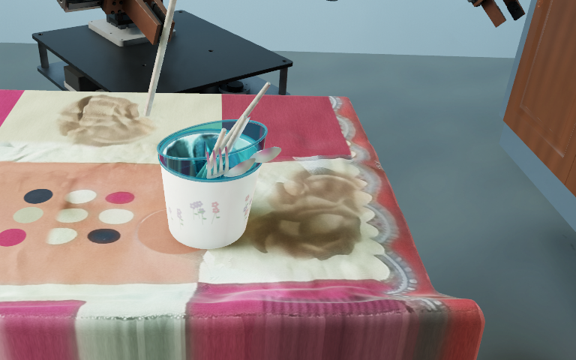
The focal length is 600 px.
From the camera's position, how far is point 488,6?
1285 millimetres

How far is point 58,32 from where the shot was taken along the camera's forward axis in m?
1.59

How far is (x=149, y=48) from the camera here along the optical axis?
153.4cm

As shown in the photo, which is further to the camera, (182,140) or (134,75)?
(134,75)

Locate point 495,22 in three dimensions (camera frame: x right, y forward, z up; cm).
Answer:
(44.8, 128.9, 34.1)

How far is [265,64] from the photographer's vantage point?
1.49m

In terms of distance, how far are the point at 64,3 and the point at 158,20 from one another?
3.89 inches

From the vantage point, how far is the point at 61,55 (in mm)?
1450

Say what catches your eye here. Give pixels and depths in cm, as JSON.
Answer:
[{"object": "steel spoon", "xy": [235, 170], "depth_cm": 64.2}, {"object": "chopstick", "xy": [145, 113], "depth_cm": 70.7}]

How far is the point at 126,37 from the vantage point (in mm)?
1545

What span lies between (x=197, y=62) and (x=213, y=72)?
0.07 metres

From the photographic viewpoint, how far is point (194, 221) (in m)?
0.70

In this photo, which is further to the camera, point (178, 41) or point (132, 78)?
point (178, 41)

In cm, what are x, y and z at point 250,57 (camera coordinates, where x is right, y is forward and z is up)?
(-9.5, 152.8, 31.4)

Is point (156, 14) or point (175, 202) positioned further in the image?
point (175, 202)

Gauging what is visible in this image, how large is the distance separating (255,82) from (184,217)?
3.171 feet

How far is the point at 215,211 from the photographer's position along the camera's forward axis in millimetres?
692

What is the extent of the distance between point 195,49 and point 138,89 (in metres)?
0.29
